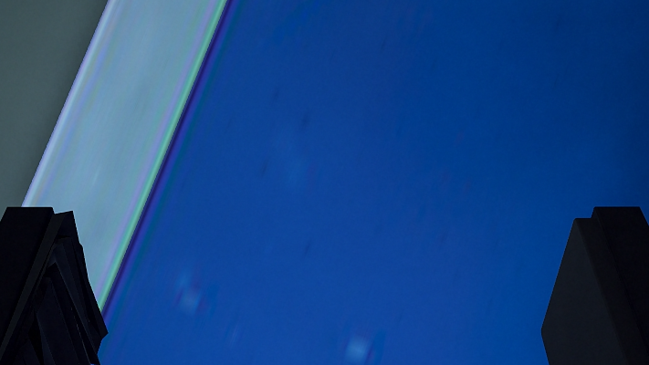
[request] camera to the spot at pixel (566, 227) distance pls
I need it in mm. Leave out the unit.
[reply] 207
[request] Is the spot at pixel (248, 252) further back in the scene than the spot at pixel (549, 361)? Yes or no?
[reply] Yes
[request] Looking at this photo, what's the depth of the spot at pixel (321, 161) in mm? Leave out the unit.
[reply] 205
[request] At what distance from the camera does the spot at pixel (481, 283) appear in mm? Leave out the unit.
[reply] 204
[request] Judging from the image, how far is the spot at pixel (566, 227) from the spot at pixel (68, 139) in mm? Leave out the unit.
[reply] 132
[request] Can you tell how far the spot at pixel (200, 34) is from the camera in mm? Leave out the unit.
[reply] 207
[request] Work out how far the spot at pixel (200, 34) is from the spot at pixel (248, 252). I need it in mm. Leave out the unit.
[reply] 59
